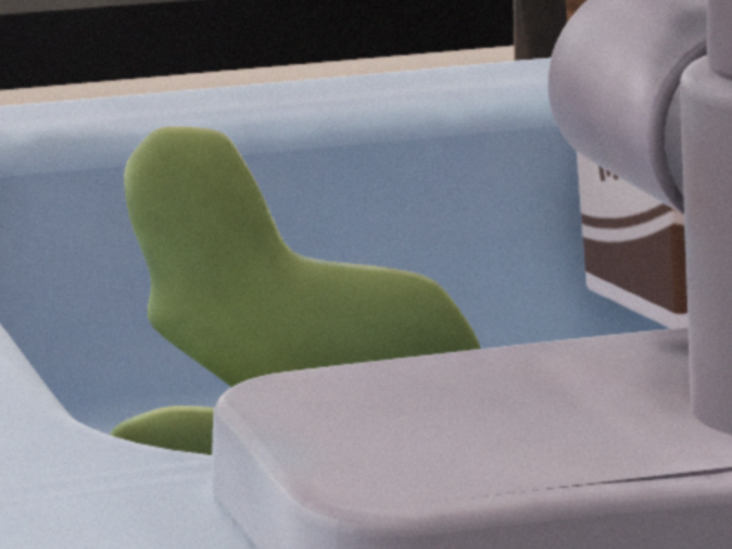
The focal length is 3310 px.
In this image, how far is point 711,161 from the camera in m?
0.363

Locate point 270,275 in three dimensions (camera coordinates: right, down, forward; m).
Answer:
(-0.012, 0.000, 0.429)

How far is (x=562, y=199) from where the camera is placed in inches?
23.44

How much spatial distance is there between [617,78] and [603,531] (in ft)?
0.208

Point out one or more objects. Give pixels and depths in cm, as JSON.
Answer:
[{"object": "gray toy faucet knob", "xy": [616, 118], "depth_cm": 39.1}]

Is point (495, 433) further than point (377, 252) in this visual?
No

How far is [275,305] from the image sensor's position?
16.94 inches

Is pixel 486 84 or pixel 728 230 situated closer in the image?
pixel 728 230

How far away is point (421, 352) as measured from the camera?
0.430 metres

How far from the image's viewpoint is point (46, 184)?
22.25 inches

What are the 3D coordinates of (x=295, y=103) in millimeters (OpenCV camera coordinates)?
(-12, -30, 583)

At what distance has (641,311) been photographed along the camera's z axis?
549mm

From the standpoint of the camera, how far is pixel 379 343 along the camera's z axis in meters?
0.430

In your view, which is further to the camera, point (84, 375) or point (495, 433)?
point (84, 375)

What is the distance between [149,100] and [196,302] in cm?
15.9

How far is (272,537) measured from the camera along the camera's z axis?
0.361 m

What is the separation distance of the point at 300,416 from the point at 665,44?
0.200 feet

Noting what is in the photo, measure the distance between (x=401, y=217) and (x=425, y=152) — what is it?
12 millimetres
